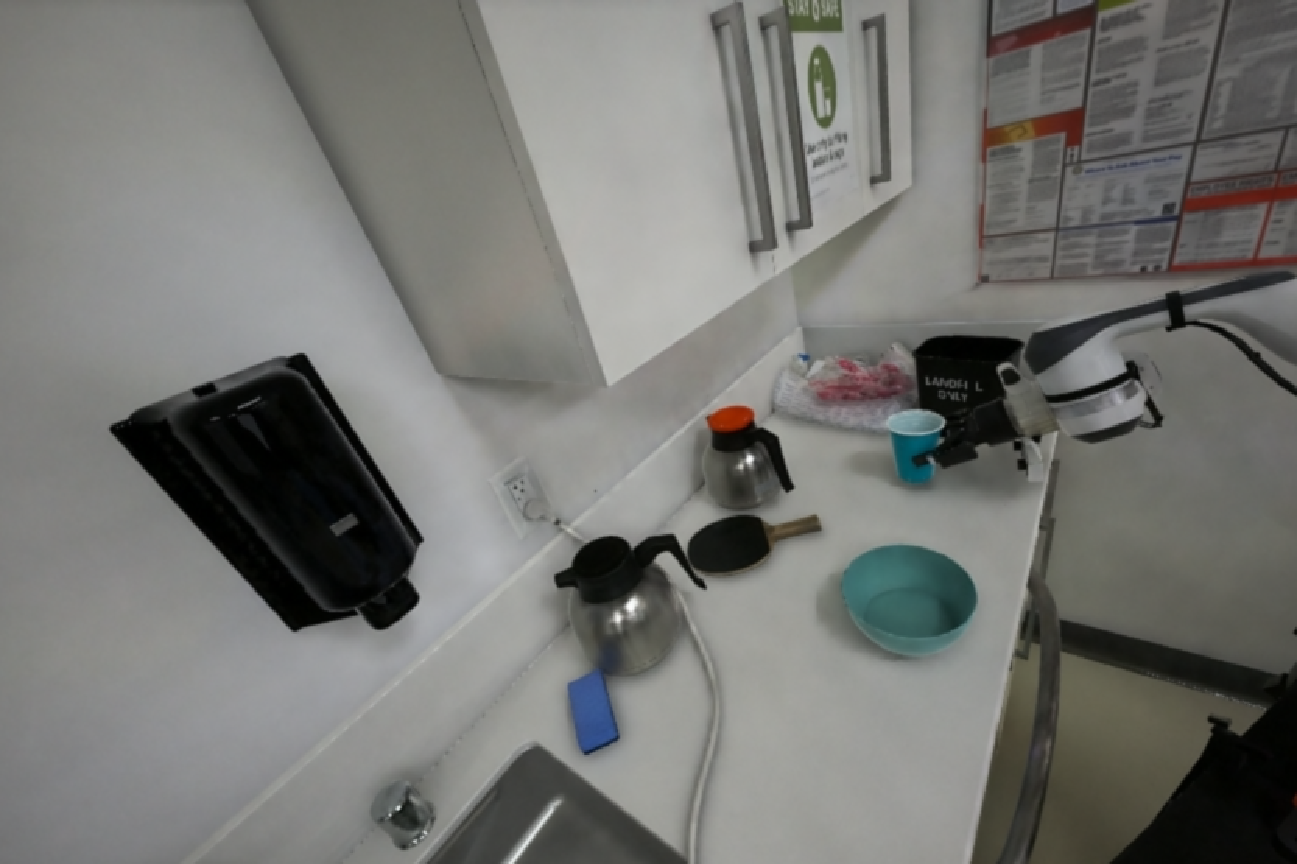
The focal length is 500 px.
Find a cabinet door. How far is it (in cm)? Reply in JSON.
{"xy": [595, 122], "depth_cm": 41.6}
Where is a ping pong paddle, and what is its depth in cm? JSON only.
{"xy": [749, 548], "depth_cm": 91.3}
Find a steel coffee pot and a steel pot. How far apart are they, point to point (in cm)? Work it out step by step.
Steel coffee pot: at (620, 634), depth: about 70.8 cm
Steel pot: at (735, 483), depth: about 98.9 cm
Offset in the image plane: about 27.1 cm
Depth offset = 98.9 - 70.8 = 28.1 cm
Straight-line distance = sqrt(offset in the image plane^2 + depth offset^2) = sqrt(27.1^2 + 28.1^2) = 39.0 cm
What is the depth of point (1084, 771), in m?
1.237
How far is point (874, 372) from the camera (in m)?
1.195
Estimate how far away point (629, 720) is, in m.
0.697
